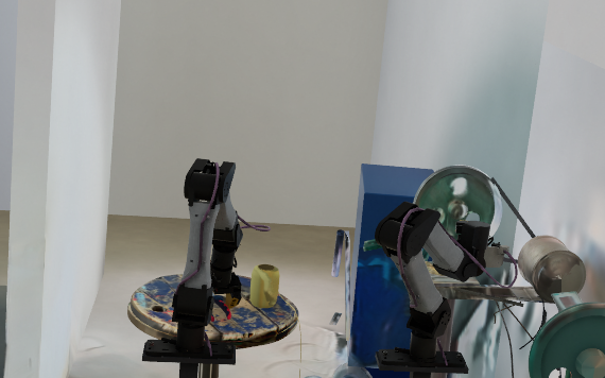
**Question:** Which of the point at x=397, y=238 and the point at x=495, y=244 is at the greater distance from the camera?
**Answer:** That's the point at x=495, y=244.

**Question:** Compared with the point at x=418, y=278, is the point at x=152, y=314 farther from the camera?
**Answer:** Yes

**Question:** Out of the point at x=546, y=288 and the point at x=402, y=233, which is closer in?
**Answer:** The point at x=402, y=233 is closer.

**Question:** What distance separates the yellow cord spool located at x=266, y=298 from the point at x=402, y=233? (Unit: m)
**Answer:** Around 0.69 m.

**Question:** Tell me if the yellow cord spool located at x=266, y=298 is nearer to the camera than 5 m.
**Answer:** Yes

